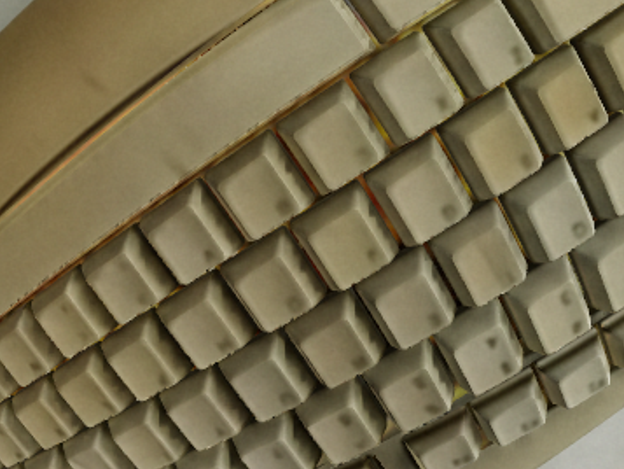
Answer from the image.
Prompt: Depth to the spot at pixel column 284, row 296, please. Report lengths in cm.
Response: 11.6

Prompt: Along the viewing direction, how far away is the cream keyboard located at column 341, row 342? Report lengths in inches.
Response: 4.6

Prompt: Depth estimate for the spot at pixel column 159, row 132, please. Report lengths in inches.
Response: 4.2

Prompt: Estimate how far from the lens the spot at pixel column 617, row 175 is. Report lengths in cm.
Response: 10.6

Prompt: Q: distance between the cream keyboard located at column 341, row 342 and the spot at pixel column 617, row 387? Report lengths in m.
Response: 0.077

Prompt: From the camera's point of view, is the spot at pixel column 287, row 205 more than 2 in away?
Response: yes

